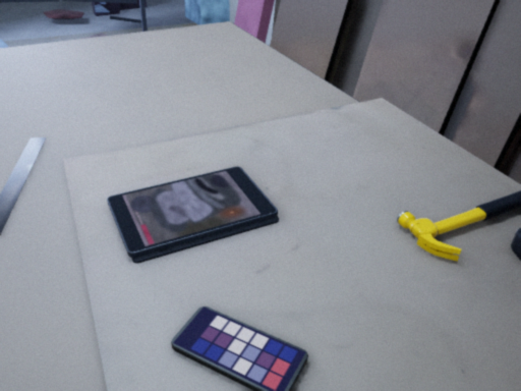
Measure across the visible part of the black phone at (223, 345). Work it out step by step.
Physical size ≈ 16.0 cm
Opposite edges: (182, 327), (298, 378)
Size in the image = √((298 − 182)² + (378 − 327)²) = 127 px
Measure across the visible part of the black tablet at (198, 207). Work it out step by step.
Physical size ≈ 25.5 cm
Opposite edges: (119, 231), (260, 190)
Size in the image = √((260 − 119)² + (231 − 190)²) = 147 px
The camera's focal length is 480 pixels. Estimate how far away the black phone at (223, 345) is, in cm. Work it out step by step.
Depth = focal length × physical size / size in the image = 480 × 16.0 / 127 = 60.5 cm
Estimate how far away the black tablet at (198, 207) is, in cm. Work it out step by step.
Depth = focal length × physical size / size in the image = 480 × 25.5 / 147 = 83.3 cm
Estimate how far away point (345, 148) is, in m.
1.04
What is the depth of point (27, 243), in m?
0.77
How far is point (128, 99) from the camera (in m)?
1.24
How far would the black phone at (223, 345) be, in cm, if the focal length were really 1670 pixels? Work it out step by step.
Depth = focal length × physical size / size in the image = 1670 × 16.0 / 127 = 210.4 cm
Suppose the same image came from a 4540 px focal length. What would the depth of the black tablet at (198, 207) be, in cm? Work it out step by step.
Depth = focal length × physical size / size in the image = 4540 × 25.5 / 147 = 787.6 cm
